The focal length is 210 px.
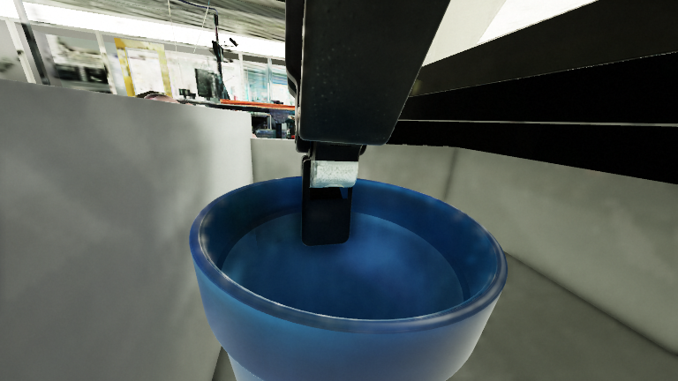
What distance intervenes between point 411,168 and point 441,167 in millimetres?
56

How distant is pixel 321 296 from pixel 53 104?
10.7 cm

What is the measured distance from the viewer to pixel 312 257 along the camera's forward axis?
99mm

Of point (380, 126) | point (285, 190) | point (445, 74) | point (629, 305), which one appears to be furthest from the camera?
point (629, 305)

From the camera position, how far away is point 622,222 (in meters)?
0.171

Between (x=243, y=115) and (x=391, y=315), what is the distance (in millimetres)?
223

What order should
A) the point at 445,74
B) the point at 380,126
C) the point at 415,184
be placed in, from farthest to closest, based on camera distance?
the point at 415,184 > the point at 445,74 > the point at 380,126

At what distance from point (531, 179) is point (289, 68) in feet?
0.951

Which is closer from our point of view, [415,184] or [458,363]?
[458,363]

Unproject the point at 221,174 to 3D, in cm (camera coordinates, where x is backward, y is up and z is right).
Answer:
(-14.1, 1.1, -8.0)

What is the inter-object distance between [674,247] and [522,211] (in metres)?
0.100

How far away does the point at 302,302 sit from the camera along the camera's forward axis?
0.332ft

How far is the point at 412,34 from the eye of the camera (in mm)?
42

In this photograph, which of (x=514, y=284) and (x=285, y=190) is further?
(x=514, y=284)

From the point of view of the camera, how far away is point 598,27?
0.065 m

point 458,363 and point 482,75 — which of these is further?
point 482,75

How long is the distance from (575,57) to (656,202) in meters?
0.189

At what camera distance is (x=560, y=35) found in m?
0.074

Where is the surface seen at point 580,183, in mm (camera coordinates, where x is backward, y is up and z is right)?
(-196, 7, 229)

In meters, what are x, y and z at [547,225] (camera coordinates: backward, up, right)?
(-0.221, -0.037, 0.223)

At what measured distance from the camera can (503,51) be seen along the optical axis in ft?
0.304

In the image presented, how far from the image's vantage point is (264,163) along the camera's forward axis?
0.273 meters

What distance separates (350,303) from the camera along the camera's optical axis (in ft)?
0.344
